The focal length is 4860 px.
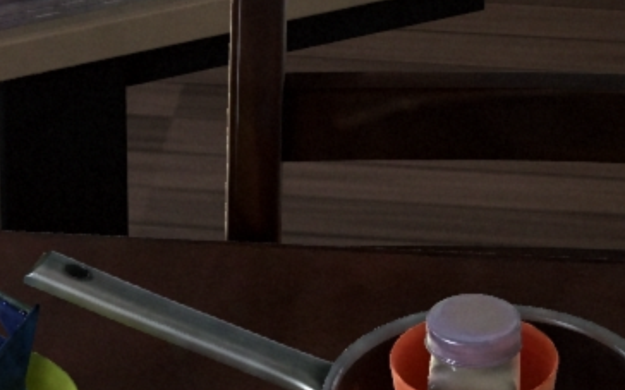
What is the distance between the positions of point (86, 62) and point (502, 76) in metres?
0.28

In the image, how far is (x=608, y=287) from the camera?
7.980 ft

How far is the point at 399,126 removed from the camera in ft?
8.17

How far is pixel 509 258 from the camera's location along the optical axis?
8.062ft

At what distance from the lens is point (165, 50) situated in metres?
2.70

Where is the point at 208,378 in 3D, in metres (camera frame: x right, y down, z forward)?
(-0.051, 0.089, 2.367)

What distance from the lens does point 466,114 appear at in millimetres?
2490

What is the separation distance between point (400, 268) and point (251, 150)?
10.0 cm

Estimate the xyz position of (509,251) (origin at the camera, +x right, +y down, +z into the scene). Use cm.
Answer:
(10.2, 2.9, 253.0)

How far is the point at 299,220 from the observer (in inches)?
154.87

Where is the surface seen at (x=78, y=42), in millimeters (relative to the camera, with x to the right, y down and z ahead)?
(-128, -83, 2651)

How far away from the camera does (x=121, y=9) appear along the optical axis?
2.66m

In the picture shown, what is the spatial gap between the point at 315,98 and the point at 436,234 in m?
1.44

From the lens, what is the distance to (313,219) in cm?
393.6

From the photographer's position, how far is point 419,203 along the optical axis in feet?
12.97
